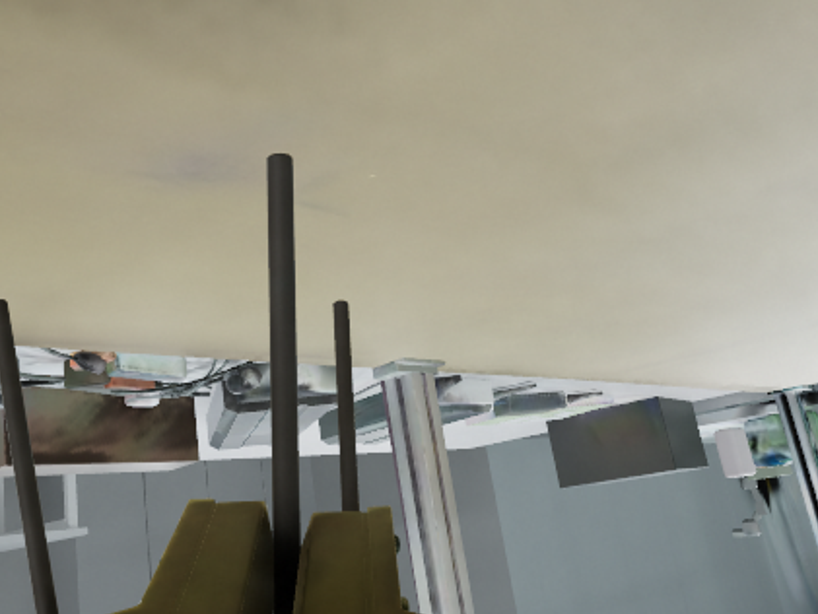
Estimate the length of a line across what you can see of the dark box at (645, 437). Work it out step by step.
Physical size ≈ 30.9 cm
Opposite edges: (552, 453), (699, 429)
Size in the image = √((699 - 552)² + (453 - 429)²) = 149 px
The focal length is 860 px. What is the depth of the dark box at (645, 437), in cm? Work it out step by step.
Distance from the camera = focal length × physical size / size in the image = 860 × 30.9 / 149 = 178.3 cm
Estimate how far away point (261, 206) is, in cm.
43.5
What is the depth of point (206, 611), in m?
0.127
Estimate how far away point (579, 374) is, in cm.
114.5
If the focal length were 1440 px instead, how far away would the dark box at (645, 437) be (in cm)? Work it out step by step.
Distance from the camera = focal length × physical size / size in the image = 1440 × 30.9 / 149 = 298.6 cm
